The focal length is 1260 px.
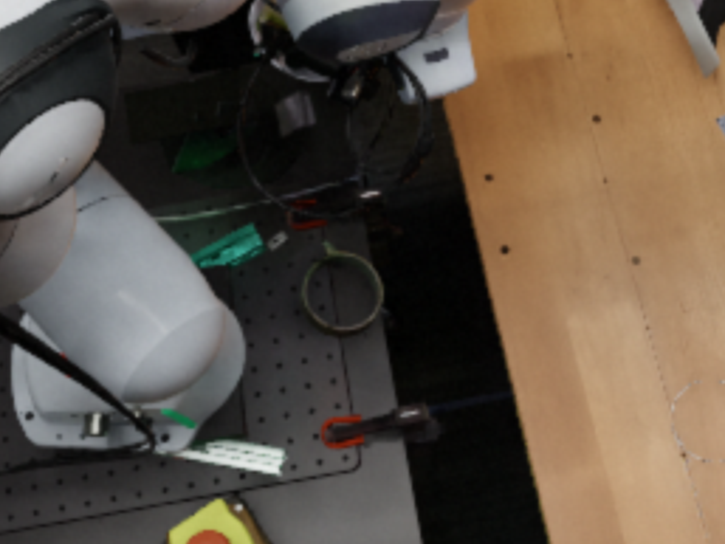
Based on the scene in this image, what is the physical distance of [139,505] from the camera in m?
1.239

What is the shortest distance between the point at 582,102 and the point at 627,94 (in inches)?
1.92

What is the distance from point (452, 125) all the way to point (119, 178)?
36.1 centimetres

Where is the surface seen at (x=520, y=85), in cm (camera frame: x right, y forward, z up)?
(16.9, 132.6, 19.8)

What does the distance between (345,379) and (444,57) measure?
37.9 centimetres

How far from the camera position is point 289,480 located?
4.046ft

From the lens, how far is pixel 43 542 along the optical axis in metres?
1.249

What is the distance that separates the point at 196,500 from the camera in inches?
49.14

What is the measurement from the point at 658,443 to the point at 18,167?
814mm

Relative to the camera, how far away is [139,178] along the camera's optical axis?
134.8cm

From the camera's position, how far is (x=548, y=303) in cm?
125.8

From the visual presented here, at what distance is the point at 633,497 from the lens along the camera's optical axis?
1199 mm

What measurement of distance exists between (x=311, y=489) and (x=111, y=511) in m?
0.194

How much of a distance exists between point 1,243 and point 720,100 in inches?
33.35

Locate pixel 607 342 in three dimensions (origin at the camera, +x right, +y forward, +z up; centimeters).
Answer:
(24.3, 124.2, -6.9)

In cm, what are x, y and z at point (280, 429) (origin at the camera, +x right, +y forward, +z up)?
(-8.0, 124.8, -15.4)

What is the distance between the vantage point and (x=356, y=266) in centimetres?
129.3

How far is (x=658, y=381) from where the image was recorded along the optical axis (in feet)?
4.026
